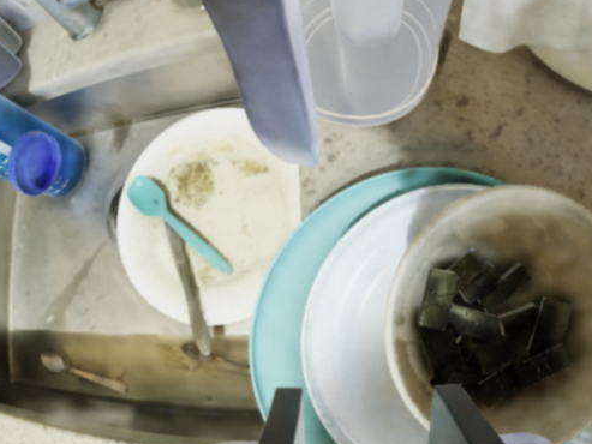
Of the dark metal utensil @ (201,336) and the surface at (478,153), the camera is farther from the dark metal utensil @ (201,336).
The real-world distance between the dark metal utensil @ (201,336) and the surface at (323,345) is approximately twenty-two centimetres.
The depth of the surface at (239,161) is fifty centimetres.
